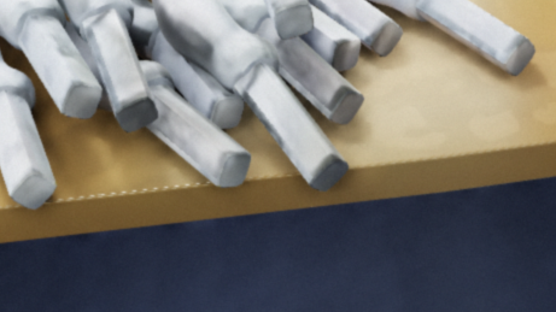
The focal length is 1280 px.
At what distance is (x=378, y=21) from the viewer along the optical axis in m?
0.81

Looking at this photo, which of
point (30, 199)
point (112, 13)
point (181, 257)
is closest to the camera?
point (30, 199)

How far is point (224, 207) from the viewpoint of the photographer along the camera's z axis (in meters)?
0.75

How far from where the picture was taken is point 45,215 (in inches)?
29.05

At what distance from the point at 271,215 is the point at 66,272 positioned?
0.994 ft

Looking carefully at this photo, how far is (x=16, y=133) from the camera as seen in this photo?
29.15 inches

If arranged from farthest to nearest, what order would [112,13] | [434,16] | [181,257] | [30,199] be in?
[181,257], [434,16], [112,13], [30,199]

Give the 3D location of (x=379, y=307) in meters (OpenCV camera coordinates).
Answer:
(0.133, 0.199, 1.676)

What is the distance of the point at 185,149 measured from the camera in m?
0.74

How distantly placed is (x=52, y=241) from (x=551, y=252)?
702mm

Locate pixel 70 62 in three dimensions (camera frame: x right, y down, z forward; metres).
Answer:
(-0.120, -0.054, 0.738)

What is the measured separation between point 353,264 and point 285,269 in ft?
0.31

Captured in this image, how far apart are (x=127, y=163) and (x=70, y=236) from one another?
3.627 ft

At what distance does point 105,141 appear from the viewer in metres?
0.78

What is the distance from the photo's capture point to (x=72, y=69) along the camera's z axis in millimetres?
731

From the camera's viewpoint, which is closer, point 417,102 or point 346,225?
point 417,102

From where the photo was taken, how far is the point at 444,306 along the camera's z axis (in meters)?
1.67

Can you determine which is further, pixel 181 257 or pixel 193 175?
pixel 181 257

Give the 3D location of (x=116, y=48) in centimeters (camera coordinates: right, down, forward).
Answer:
(-9.5, -6.3, 74.8)

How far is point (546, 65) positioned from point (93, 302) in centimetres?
104.1

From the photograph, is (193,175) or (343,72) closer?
(193,175)

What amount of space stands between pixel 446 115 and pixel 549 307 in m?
0.94

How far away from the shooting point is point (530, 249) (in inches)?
68.62
